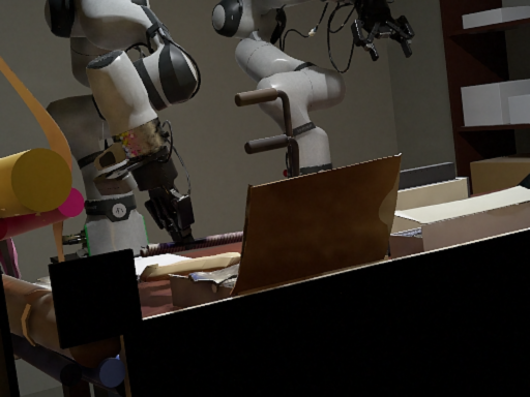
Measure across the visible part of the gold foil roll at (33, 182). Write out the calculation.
Physical span ≈ 8.3 cm
Opposite edges: (29, 149), (38, 212)
Span in the image = √((38 - 29)² + (212 - 149)²) = 64 px
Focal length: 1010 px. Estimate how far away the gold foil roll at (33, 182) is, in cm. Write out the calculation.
Depth = focal length · physical span / span in the image = 1010 · 8.3 / 64 = 131.0 cm
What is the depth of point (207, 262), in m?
1.93
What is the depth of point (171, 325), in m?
1.38
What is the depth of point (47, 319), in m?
1.39
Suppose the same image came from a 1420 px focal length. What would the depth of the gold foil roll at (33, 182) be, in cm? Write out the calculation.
Depth = focal length · physical span / span in the image = 1420 · 8.3 / 64 = 184.2 cm
